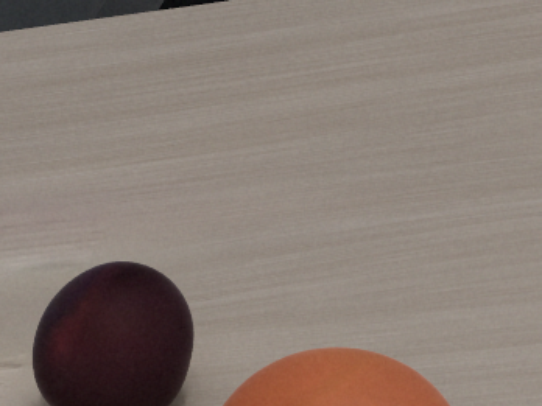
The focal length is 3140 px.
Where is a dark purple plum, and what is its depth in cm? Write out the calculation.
Position in the image: (91, 346)
Endpoints: (37, 325), (189, 363)
Span in pixels = √((189 − 37)² + (363 − 325)²) = 157 px
Physical span ≈ 5.0 cm
Depth = focal length × physical span ÷ span in pixels = 3140 × 5.0 ÷ 157 = 100.0 cm
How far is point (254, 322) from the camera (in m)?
1.047
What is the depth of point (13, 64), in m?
1.303
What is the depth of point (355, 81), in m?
1.202
